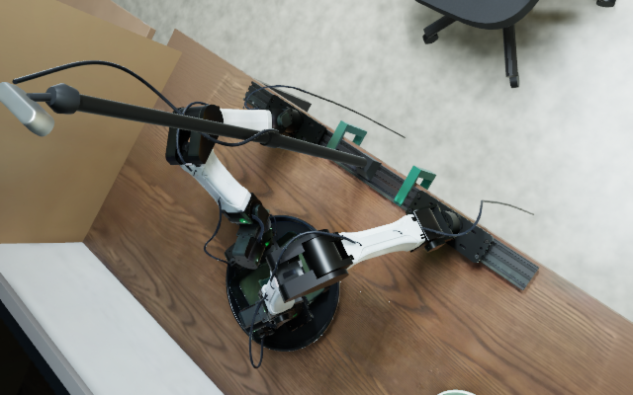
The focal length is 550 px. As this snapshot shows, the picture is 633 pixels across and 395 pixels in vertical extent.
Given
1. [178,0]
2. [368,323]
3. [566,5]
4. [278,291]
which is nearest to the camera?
[278,291]

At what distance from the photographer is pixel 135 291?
1.76m

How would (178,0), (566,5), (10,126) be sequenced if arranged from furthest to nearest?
(178,0), (566,5), (10,126)

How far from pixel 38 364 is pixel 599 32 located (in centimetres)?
194.3

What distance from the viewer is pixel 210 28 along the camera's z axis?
2.67m

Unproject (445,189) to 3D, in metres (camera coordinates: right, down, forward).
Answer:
(0.480, -0.031, 2.028)

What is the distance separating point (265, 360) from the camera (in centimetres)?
149.4

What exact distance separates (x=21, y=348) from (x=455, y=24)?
1.77 m

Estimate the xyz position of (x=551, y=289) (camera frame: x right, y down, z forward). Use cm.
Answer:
(49.4, 19.4, 114.6)

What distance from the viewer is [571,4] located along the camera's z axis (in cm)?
185.1

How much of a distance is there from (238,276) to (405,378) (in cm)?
52.3

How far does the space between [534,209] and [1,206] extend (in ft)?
5.53

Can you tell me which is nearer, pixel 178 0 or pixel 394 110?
pixel 394 110

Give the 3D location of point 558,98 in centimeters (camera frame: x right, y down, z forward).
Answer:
(82.1, -33.8, 185.3)

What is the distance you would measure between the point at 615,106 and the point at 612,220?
0.37 metres

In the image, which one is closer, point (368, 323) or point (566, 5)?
point (368, 323)

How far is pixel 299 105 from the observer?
2.28m

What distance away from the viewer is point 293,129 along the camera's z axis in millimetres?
1421

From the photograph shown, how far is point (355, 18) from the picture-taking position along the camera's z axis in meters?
2.27

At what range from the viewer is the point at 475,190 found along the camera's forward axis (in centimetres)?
197.3

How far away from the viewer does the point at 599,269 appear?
175.7 cm

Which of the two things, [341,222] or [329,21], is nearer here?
[341,222]

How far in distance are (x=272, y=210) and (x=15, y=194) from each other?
2.498 ft
